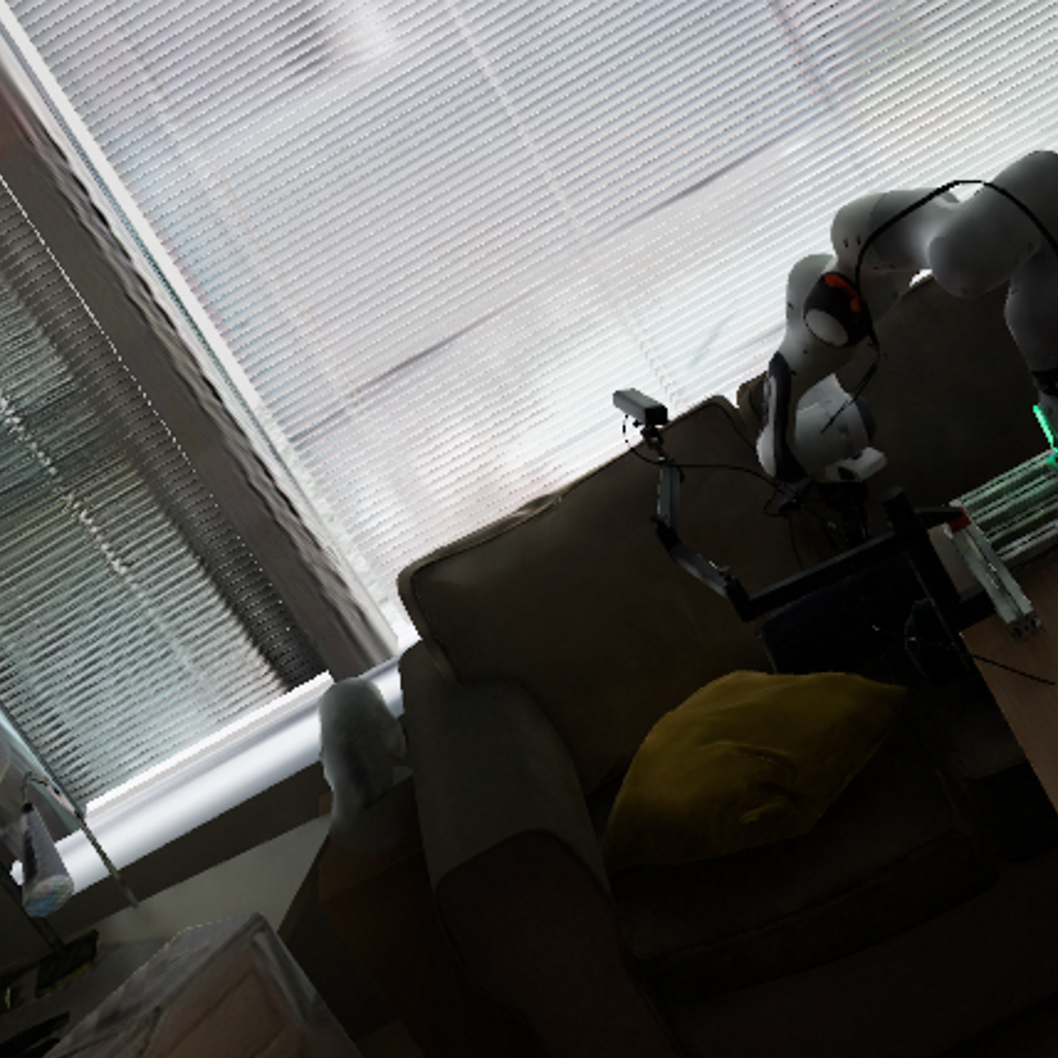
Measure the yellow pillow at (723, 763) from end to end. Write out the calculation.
Actual size ≈ 44.3 cm
Opposite edges: (618, 791), (894, 720)
Apparent size = sqrt((894 - 618)^2 + (791 - 720)^2) = 285 px
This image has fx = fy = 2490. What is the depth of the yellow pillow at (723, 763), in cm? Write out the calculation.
Depth = focal length * actual size / apparent size = 2490 * 44.3 / 285 = 387.0 cm
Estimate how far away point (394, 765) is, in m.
4.130
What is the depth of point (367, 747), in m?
4.181
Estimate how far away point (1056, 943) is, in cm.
384.3
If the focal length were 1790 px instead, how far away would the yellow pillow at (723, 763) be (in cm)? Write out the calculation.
Depth = focal length * actual size / apparent size = 1790 * 44.3 / 285 = 278.2 cm
